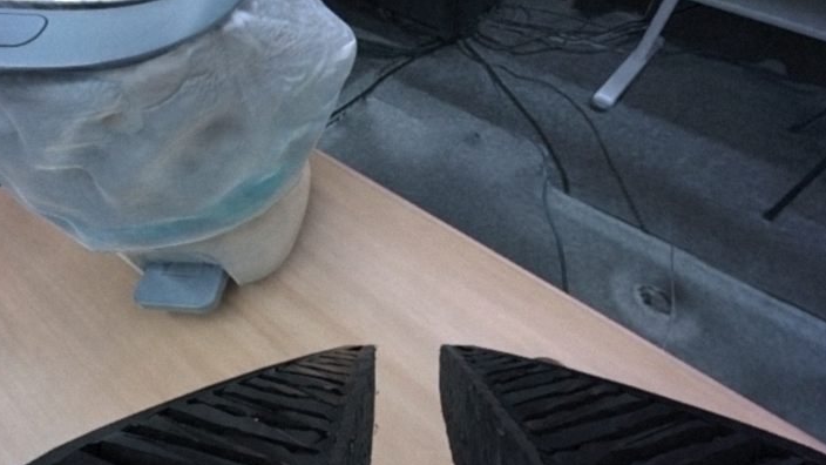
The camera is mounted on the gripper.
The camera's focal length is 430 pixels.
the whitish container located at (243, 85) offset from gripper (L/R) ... 81 mm left
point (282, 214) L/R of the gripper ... Left
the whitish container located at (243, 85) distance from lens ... 235 mm
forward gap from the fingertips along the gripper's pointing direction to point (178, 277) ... 273 mm
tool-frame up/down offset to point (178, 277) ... 54 mm down
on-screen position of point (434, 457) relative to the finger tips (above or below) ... Below
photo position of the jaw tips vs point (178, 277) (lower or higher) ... Lower
